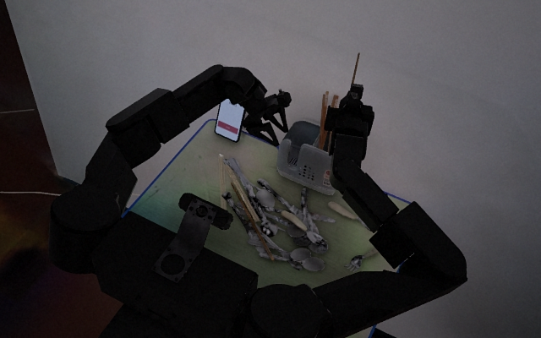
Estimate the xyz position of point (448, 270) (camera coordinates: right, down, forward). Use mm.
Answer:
(331, 189, 1146)

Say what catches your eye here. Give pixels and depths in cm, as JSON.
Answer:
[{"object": "fork", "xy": [310, 234], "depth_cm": 153.0}]

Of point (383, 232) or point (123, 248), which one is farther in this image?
point (383, 232)

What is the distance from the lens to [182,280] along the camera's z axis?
100.6 cm

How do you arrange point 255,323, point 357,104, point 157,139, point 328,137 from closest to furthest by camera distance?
1. point 255,323
2. point 357,104
3. point 157,139
4. point 328,137

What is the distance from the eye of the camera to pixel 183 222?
3.443 ft

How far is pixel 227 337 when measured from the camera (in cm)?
101.0

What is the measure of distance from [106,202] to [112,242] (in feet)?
0.34

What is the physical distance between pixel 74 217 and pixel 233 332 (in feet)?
1.10

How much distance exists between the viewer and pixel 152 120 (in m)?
1.41

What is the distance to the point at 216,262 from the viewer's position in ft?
3.38

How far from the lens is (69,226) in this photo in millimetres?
1044

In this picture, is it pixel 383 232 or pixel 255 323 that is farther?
pixel 383 232

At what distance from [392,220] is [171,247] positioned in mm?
422

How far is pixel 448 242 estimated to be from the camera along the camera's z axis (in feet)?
3.89

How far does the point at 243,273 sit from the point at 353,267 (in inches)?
21.11

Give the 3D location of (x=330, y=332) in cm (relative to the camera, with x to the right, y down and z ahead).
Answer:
(10.0, 27.4, 103.2)

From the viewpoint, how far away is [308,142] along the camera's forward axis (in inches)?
64.43
